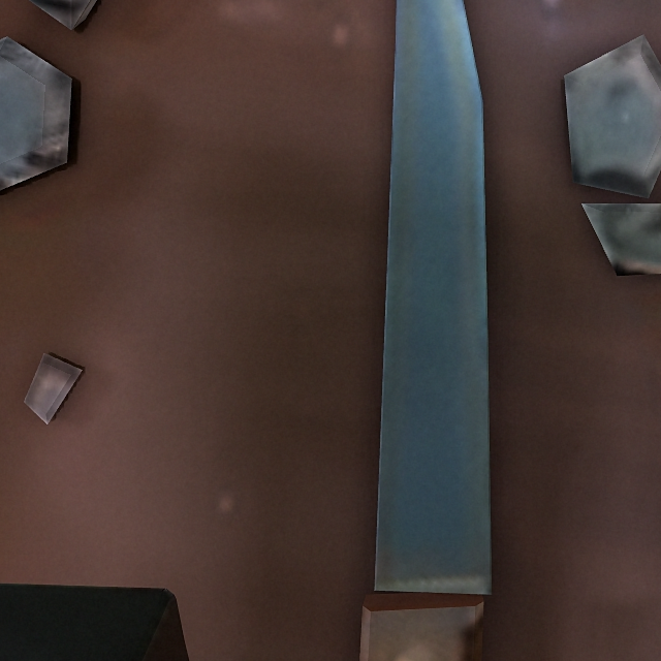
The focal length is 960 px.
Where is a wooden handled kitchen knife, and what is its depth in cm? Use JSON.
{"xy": [452, 543], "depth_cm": 15.7}
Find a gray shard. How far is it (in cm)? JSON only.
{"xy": [631, 148], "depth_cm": 17.4}
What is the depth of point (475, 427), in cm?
15.8
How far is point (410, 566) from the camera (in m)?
0.156
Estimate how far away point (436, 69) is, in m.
0.162
